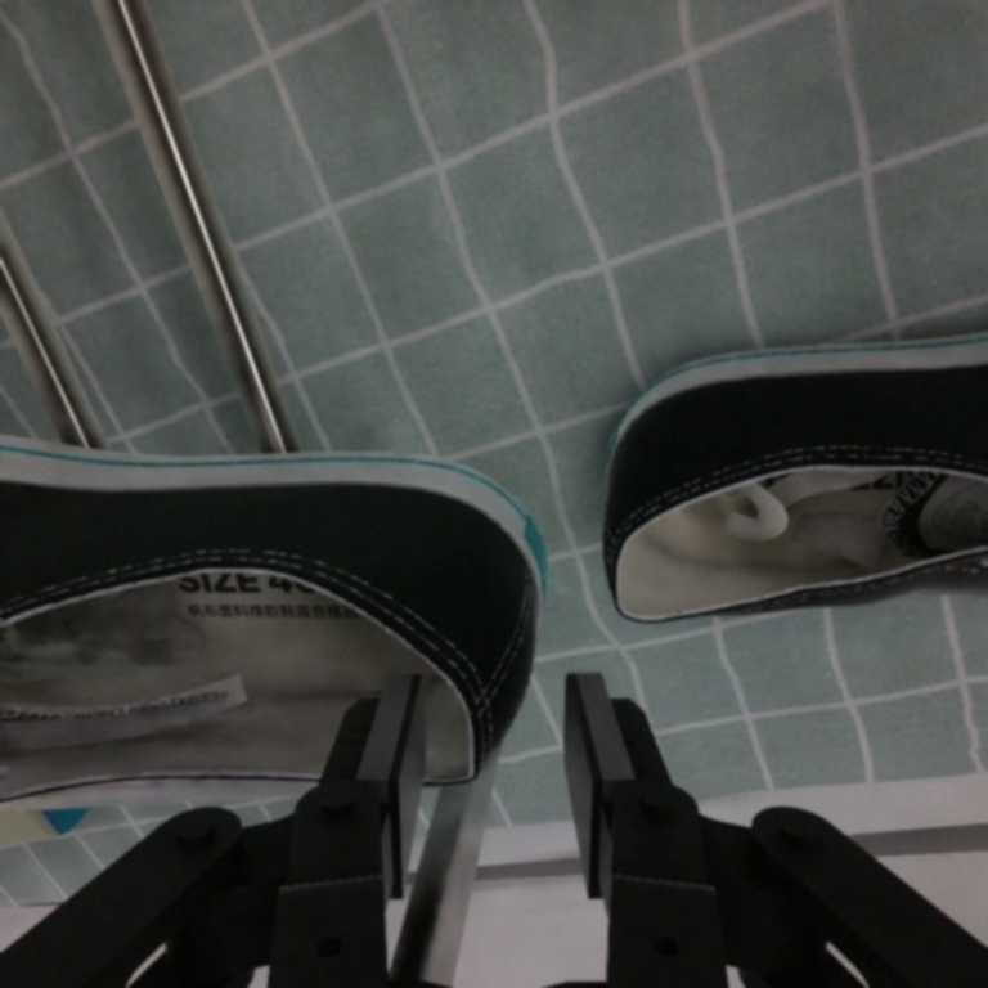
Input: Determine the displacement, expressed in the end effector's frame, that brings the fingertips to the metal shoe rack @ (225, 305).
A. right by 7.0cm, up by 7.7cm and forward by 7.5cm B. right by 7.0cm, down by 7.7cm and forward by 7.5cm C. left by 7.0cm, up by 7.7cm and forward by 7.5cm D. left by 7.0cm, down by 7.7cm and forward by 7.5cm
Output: C.
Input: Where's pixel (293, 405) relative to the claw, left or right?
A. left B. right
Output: A.
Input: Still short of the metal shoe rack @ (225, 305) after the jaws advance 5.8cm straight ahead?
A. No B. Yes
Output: B.
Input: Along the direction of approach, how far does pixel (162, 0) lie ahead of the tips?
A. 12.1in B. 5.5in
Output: B.
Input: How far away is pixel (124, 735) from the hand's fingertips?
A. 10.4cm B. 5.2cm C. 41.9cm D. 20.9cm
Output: A.
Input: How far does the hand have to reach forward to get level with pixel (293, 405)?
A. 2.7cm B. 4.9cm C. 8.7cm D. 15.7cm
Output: D.
